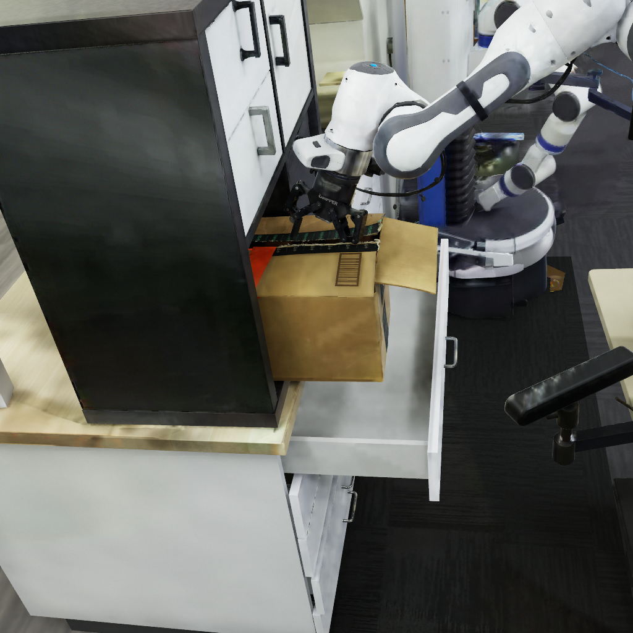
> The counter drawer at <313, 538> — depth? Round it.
169 centimeters
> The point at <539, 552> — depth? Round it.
212 centimeters
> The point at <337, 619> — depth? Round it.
203 centimeters
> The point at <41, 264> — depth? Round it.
127 centimeters
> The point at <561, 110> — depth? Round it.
247 centimeters
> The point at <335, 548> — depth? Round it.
192 centimeters
